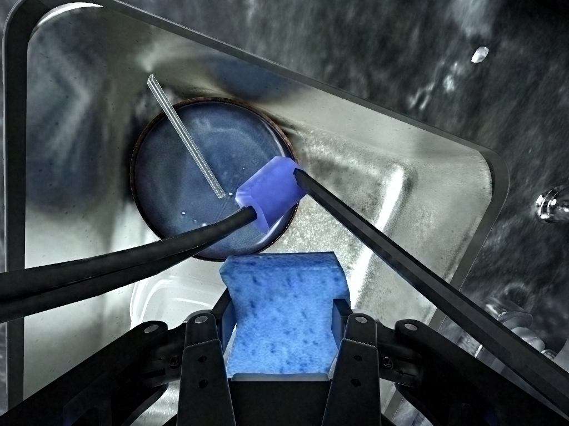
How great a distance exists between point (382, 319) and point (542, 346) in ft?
0.49

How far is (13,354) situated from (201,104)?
0.29 metres

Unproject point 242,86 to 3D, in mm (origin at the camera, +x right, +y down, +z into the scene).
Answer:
(-41, -125, 194)

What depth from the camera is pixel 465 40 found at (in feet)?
0.49

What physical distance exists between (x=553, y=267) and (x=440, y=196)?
0.14 metres

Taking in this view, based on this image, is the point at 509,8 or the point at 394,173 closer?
the point at 509,8

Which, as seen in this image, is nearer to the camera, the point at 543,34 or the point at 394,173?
the point at 543,34

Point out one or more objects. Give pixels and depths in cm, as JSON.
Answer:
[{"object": "clear straw", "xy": [176, 121], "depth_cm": 22.6}]

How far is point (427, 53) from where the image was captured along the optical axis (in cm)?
14.9

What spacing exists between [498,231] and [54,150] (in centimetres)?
41.1

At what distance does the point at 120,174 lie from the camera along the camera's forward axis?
24.2 cm

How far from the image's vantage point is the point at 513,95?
0.17m

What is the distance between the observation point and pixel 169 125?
0.24 m

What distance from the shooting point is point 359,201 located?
0.32 meters

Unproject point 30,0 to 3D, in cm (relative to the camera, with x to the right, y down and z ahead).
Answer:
(-14.7, -12.3, 11.4)

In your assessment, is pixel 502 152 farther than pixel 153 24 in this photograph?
Yes

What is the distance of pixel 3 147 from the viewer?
0.418ft

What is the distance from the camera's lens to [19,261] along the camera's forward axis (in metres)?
0.15
